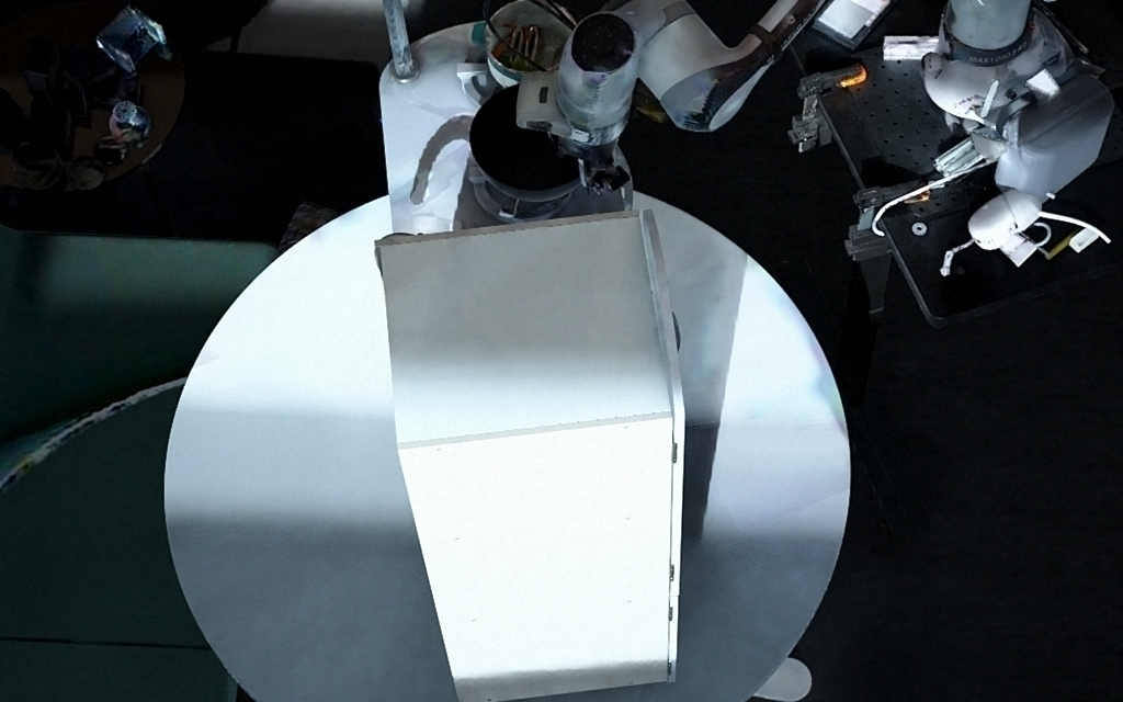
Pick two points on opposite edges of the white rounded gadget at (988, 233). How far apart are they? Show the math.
Physical size ≈ 6.0 cm
Endpoints: (975, 211), (997, 247)
Size in pixels = sqrt((997 - 975)^2 + (247 - 211)^2) = 42 px
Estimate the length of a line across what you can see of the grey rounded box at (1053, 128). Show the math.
Physical size ≈ 19.8 cm
Endpoints: (994, 179), (1103, 85)
Size in pixels = sqrt((1103 - 994)^2 + (179 - 85)^2) = 144 px
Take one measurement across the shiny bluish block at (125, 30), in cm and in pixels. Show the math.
Physical size ≈ 8.4 cm
Endpoints: (114, 19), (146, 52)
Size in pixels = sqrt((146 - 114)^2 + (52 - 19)^2) = 46 px
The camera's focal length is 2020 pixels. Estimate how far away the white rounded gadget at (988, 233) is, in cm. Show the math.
Distance = focal length * physical size / size in pixels = 2020 * 6.0 / 42 = 288.6 cm
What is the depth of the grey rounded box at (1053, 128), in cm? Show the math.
Distance = focal length * physical size / size in pixels = 2020 * 19.8 / 144 = 277.8 cm
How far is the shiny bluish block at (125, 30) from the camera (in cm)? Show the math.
Distance = focal length * physical size / size in pixels = 2020 * 8.4 / 46 = 368.9 cm
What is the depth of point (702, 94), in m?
2.239
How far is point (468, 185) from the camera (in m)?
2.648
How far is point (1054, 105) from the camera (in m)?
2.827
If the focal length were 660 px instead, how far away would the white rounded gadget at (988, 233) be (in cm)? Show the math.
Distance = focal length * physical size / size in pixels = 660 * 6.0 / 42 = 94.3 cm
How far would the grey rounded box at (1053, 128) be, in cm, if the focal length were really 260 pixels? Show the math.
Distance = focal length * physical size / size in pixels = 260 * 19.8 / 144 = 35.8 cm
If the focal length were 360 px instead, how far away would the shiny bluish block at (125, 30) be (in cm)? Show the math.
Distance = focal length * physical size / size in pixels = 360 * 8.4 / 46 = 65.7 cm
